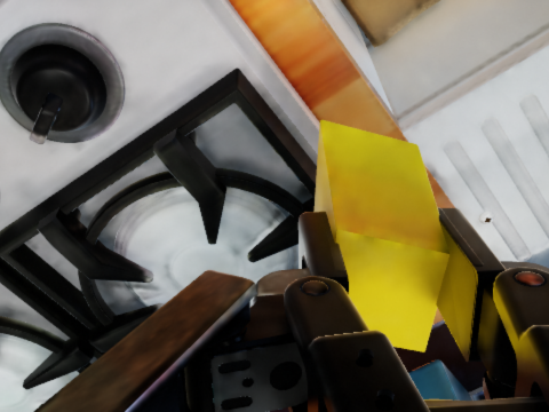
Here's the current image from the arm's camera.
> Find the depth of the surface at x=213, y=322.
10.7 centimetres.
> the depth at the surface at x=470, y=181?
Around 31.7 centimetres.
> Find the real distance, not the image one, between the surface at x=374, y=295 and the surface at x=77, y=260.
Around 16.4 centimetres.
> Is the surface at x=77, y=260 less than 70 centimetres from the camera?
Yep
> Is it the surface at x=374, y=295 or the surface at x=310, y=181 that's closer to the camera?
The surface at x=374, y=295, I think.
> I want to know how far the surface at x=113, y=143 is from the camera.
Depth: 27.6 centimetres.
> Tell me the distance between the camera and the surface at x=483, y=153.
That's 30.6 centimetres.
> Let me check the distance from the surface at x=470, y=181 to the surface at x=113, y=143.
Close to 16.4 centimetres.
